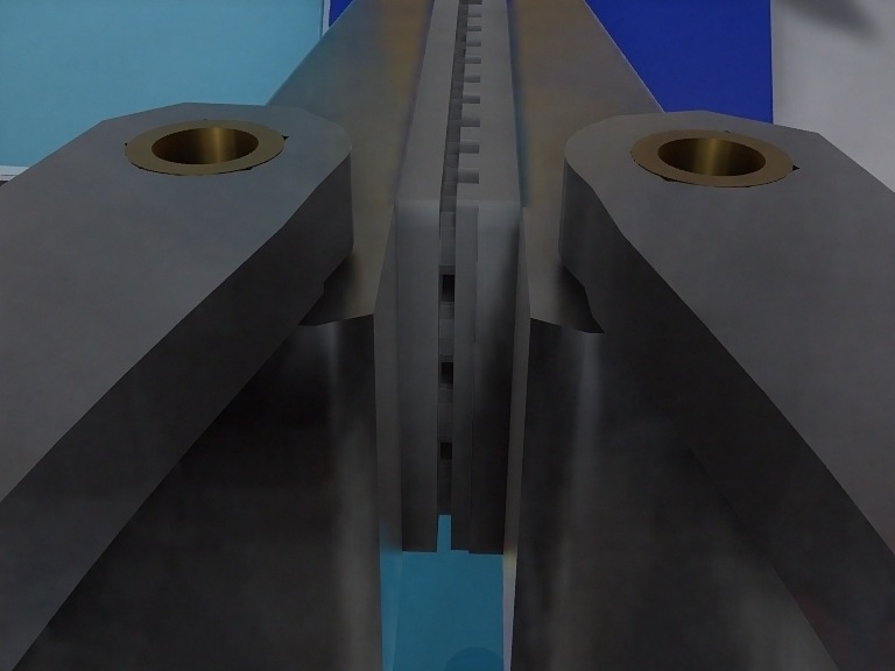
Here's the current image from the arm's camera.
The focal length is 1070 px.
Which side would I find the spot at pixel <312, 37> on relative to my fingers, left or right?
left
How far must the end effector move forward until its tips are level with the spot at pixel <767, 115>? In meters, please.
0.016
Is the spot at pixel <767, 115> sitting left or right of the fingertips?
right
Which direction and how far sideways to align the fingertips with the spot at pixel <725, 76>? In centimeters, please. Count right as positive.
2.8
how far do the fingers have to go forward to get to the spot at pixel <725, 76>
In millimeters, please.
19
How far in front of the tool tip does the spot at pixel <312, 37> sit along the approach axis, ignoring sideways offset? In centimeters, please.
2.5
